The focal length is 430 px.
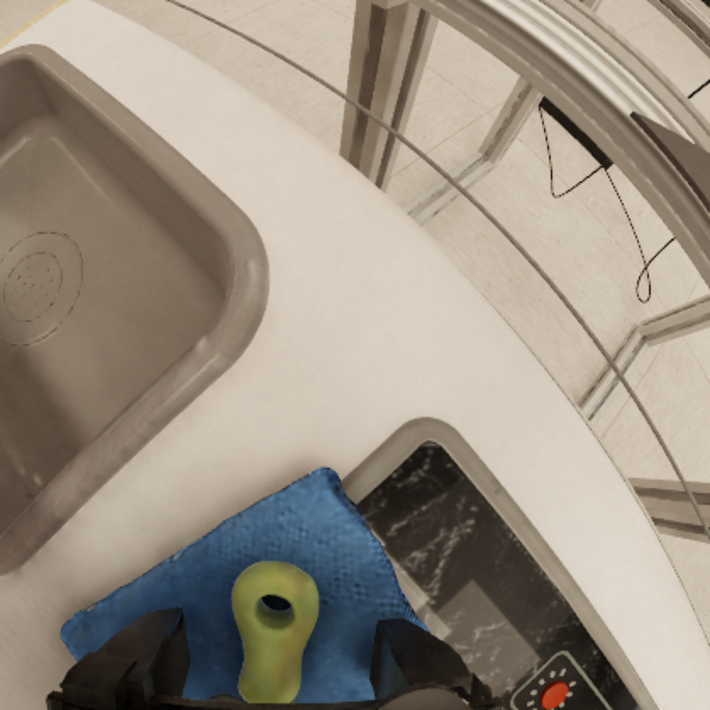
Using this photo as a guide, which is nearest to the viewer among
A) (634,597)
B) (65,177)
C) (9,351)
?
(634,597)

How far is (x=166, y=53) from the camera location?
15.8 cm

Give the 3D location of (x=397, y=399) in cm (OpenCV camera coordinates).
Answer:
(1.3, 1.4, 13.6)

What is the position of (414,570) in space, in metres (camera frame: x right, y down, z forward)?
(0.020, 0.065, 0.121)

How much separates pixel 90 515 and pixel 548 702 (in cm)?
18.0

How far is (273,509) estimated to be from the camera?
112 millimetres

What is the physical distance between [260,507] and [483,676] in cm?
10.0

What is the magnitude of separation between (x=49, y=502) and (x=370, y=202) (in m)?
0.150

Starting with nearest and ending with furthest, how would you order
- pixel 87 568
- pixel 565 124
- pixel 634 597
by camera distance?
pixel 87 568, pixel 634 597, pixel 565 124

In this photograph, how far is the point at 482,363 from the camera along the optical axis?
0.465 ft

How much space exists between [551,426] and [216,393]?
114mm

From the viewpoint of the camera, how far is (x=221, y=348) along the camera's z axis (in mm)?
125

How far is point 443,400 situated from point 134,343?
138 mm

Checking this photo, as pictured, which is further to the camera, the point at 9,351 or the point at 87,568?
the point at 9,351

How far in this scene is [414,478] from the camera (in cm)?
12.7

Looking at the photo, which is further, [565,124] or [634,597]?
[565,124]

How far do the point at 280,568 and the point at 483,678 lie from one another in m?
0.088

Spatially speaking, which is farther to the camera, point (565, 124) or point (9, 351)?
point (565, 124)

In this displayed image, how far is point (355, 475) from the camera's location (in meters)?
0.126

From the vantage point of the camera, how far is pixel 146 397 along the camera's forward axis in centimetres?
11.9

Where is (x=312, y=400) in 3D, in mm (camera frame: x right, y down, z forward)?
(-13, 14, 132)

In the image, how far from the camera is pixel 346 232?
0.477 feet

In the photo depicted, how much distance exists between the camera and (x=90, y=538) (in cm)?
11.4
